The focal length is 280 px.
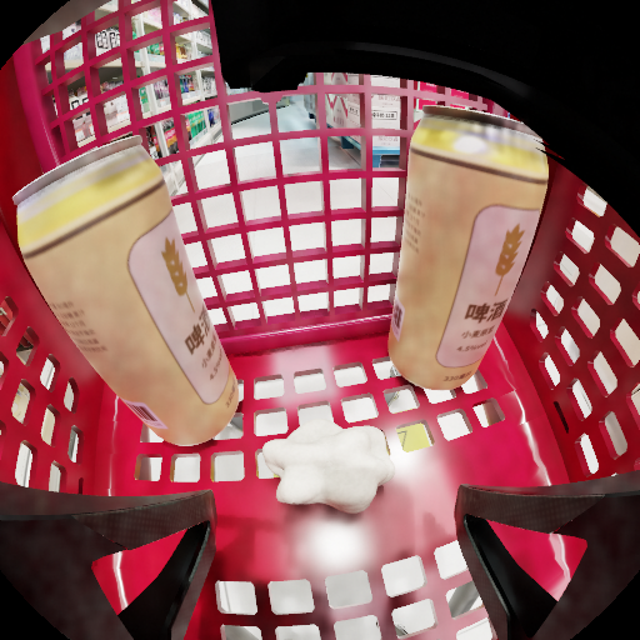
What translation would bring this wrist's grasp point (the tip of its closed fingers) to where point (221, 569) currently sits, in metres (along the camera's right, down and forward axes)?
(-0.053, 0.059, 0.018)

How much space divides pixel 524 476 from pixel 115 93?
11.75 inches

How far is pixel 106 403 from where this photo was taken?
157 millimetres

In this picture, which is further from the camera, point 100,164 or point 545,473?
point 545,473

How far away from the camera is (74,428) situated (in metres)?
0.12

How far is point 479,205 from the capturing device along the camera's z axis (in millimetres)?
84

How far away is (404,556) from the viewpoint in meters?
0.10

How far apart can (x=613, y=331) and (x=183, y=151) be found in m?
0.23

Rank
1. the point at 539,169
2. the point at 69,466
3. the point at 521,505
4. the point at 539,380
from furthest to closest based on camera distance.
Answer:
the point at 539,380
the point at 69,466
the point at 539,169
the point at 521,505

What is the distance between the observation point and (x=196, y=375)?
4.57 inches

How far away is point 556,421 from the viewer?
0.12 meters

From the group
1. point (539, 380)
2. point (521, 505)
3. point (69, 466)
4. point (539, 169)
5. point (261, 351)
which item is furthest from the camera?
point (261, 351)

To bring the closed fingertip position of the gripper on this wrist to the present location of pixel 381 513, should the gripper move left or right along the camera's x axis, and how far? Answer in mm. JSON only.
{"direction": "right", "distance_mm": 25}

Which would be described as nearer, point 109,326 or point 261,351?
point 109,326

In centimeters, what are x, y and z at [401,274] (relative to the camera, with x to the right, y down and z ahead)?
(4.2, -2.3, 13.8)

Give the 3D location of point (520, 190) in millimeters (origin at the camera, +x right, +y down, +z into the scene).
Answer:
(72, -46, 75)

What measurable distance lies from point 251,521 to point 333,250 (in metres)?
0.16

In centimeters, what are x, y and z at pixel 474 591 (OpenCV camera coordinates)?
(13.9, 24.5, 13.7)

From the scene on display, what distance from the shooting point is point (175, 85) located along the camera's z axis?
8.6 cm

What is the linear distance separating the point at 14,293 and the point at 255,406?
0.16m

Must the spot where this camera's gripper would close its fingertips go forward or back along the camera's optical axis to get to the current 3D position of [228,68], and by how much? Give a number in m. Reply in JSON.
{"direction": "back", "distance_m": 0.063}

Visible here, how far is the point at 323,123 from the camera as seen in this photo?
4.40 inches

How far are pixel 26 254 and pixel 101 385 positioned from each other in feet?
0.48

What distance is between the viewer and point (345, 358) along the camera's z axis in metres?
0.19

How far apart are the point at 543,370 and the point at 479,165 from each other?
0.14 m

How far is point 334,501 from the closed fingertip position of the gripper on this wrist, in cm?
3.4

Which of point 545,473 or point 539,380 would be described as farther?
point 539,380
